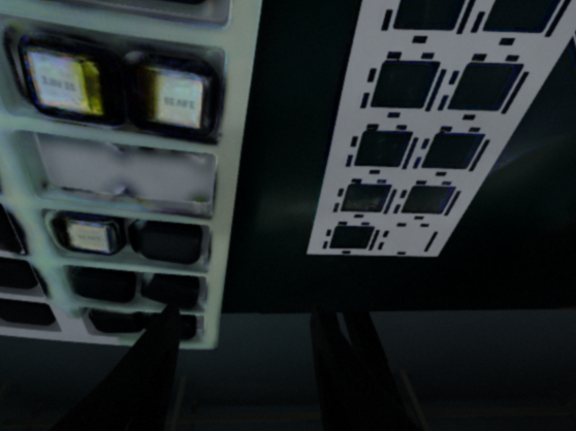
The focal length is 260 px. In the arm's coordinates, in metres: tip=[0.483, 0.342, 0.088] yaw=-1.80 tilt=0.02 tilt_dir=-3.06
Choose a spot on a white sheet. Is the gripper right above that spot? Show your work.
White sheet: at (544, 58)
Going straight down, the gripper lands at: (250, 180)
Offset right in the picture ≈ 0.164 m
Offset up in the picture ≈ 0.078 m
Picture right, in the arm's axes = (cos(yaw), sin(yaw)) = (cos(-1.80), sin(-1.80)) = (-0.227, -0.974)
Picture up, in the arm's axes = (-sin(yaw), cos(yaw)) = (0.974, -0.227)
Move = offset right × picture right + offset up × picture up = 0.164 × (-0.227, -0.974) + 0.078 × (0.974, -0.227) = (0.039, -0.177) m
Target = tip + move = (0.483, 0.342) + (0.039, -0.177) = (0.522, 0.165) m
Distance to move = √(0.039² + (-0.177)²) = 0.181 m
Lined up (within 0.02 m)? 0.181 ≥ 0.02, so no
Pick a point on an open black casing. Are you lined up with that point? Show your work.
Open black casing: at (110, 236)
Going straight down, the gripper lands at: (250, 180)
Offset right in the picture ≈ -0.103 m
Offset up in the picture ≈ -0.035 m
Picture right, in the arm's axes = (cos(yaw), sin(yaw)) = (cos(-1.80), sin(-1.80)) = (-0.227, -0.974)
Picture up, in the arm's axes = (-sin(yaw), cos(yaw)) = (0.974, -0.227)
Move = offset right × picture right + offset up × picture up = -0.103 × (-0.227, -0.974) + (-0.035) × (0.974, -0.227) = (-0.011, 0.108) m
Target = tip + move = (0.483, 0.342) + (-0.011, 0.108) = (0.472, 0.450) m
Distance to move = √((-0.011)² + 0.108²) = 0.109 m
Lined up (within 0.02 m)? 0.109 ≥ 0.02, so no
